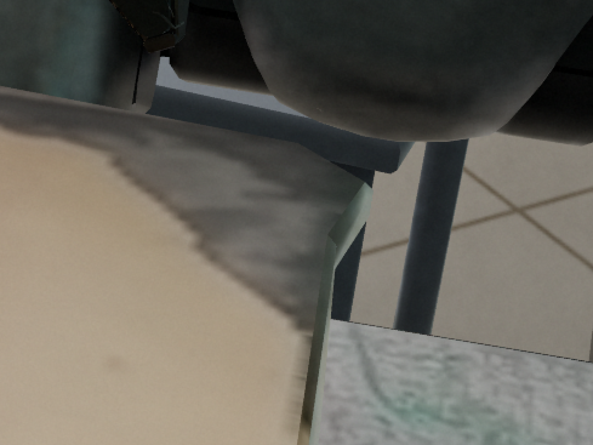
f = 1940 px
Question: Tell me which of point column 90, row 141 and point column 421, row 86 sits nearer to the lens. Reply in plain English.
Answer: I'd say point column 90, row 141.

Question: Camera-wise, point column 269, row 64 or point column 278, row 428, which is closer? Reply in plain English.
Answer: The closer one is point column 278, row 428.

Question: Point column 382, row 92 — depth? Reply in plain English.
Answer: The camera is 528 mm from point column 382, row 92.

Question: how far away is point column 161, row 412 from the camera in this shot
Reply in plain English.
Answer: I'd say 183 mm.

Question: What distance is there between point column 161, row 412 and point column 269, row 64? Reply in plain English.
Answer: I get 358 mm.

